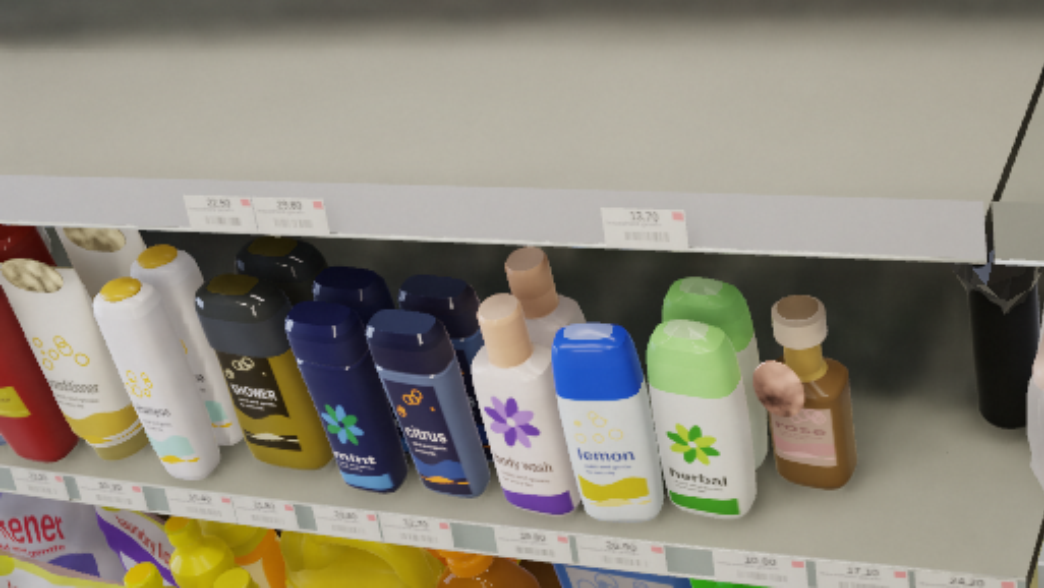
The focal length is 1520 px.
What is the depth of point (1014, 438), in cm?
100.6
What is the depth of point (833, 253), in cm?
79.1
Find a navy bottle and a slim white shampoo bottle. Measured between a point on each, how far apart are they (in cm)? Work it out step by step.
Navy bottle: at (367, 464), depth ≈ 104.9 cm
Slim white shampoo bottle: at (129, 338), depth ≈ 105.1 cm
Gap across the image ≈ 18.6 cm
Depth gap = 105.1 − 104.9 = 0.2 cm
Distance = √(gap across the image² + depth gap²) = √(18.6² + 0.2²) = 18.6 cm
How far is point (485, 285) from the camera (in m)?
1.240
